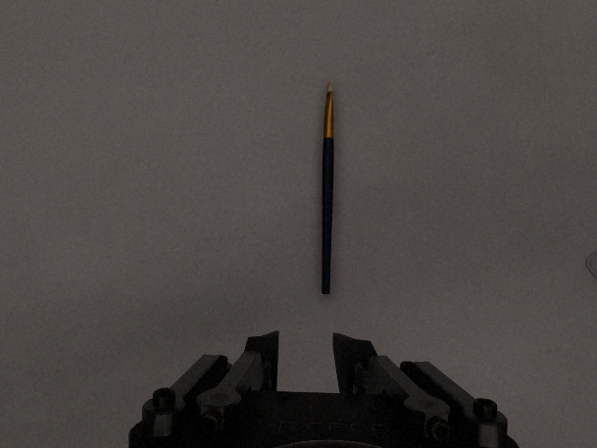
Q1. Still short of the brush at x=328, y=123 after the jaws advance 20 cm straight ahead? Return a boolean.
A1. False

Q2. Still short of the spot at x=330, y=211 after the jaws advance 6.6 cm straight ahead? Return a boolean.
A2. True

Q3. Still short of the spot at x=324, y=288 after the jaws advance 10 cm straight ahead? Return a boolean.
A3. False

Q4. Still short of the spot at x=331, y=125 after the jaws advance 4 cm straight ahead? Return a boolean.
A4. True

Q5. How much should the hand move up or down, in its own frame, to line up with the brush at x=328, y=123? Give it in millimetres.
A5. 121 up

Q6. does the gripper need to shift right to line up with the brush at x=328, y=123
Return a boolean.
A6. True

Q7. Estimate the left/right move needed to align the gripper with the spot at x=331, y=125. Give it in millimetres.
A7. 22 right

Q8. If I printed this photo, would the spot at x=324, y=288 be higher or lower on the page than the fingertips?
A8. Higher

